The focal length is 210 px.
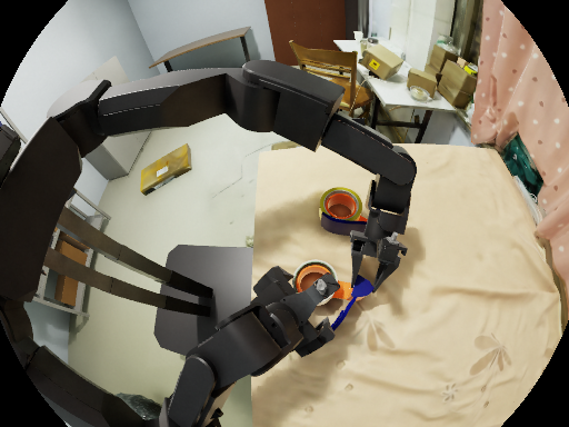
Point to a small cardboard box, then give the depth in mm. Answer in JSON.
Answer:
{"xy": [419, 80], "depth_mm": 777}

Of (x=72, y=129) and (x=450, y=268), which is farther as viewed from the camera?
(x=450, y=268)

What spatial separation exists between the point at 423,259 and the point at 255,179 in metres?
1.349

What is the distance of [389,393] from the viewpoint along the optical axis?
27.7 cm

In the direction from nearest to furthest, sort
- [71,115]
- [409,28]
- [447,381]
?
[71,115]
[447,381]
[409,28]

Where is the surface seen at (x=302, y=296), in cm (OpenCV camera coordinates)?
(2.4, 10.9, 25.9)

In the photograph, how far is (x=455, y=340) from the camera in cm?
28.5

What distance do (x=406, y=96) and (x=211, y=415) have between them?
1287 millimetres

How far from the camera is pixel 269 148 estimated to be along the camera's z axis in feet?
5.688

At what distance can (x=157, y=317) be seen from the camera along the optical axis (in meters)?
0.893

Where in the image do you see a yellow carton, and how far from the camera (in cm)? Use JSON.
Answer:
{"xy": [176, 159], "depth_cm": 172.9}

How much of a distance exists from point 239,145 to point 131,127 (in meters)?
1.635

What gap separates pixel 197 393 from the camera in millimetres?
164

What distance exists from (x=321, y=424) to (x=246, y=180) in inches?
60.21

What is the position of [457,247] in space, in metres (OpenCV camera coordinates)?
(0.437, 0.086, 0.398)

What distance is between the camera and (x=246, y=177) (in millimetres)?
1601

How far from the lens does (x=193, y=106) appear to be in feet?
0.969

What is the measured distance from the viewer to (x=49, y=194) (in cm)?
16.4

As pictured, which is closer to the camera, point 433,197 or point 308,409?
point 308,409
